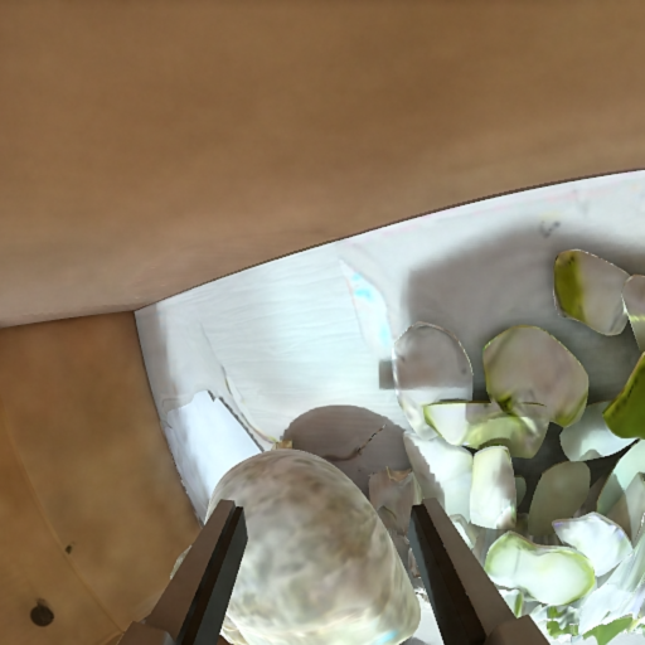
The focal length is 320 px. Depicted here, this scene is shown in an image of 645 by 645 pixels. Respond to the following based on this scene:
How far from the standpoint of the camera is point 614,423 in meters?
0.073

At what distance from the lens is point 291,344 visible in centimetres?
17.9

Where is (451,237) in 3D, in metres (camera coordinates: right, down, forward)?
(0.056, -0.037, 0.126)

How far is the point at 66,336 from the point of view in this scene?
0.209 metres

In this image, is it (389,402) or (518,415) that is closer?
(518,415)

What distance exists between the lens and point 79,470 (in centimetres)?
19.6

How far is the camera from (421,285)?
0.447 feet

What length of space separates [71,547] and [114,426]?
0.125m

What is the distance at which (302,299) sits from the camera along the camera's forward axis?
170 millimetres

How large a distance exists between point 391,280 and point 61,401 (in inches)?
10.59

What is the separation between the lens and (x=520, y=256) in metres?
0.111

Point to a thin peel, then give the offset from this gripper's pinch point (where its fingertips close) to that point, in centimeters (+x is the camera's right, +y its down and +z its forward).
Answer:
[423, 379], offset (4.4, -2.9, 6.3)

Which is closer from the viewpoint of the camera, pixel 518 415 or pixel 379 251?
pixel 518 415

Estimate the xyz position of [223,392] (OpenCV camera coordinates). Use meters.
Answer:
(-0.071, 0.050, 0.218)

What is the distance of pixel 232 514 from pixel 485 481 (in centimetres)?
10.5

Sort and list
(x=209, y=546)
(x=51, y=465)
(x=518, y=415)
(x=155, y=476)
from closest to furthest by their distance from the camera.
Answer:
(x=209, y=546) < (x=518, y=415) < (x=51, y=465) < (x=155, y=476)

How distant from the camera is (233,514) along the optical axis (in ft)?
0.224

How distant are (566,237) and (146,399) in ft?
1.116
